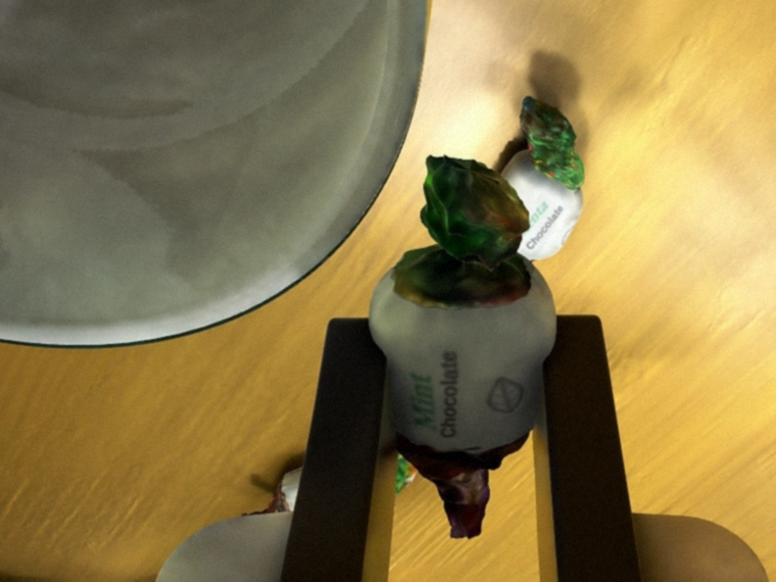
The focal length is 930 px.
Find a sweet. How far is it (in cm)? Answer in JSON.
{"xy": [470, 304], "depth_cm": 9.6}
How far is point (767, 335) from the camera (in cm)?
26.0
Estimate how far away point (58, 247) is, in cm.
16.2
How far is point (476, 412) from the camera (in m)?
0.101
